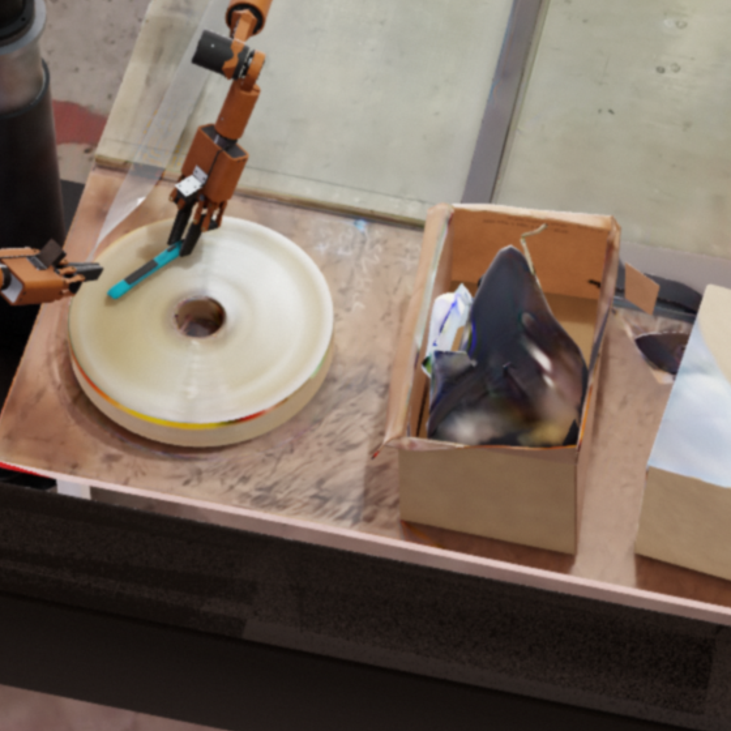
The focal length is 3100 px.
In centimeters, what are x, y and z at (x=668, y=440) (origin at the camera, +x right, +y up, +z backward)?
(42.0, -10.4, -428.4)

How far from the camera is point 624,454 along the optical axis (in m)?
4.546

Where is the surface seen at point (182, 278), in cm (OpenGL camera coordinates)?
(-27.6, 13.1, -466.0)

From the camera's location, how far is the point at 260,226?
4.718 m

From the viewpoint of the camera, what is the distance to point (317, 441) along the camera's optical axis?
455.4cm

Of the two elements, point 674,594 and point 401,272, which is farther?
point 401,272

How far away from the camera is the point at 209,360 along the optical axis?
4.571 meters

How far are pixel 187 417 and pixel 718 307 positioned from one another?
2.575ft

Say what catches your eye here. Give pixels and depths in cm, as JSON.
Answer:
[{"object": "teal utility knife", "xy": [140, 276], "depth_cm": 463.4}, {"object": "open brown cardboard box", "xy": [486, 483], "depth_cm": 436.2}, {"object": "dark straightedge bar", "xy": [501, 84], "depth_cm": 490.8}]

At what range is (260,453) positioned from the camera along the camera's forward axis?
4540 millimetres

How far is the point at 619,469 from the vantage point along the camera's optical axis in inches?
178.42

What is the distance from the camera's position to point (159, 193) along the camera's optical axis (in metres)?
4.821

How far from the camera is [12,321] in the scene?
16.715ft

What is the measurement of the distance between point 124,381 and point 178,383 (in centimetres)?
7.9

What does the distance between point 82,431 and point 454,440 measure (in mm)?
587

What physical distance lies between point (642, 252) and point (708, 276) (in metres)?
0.106
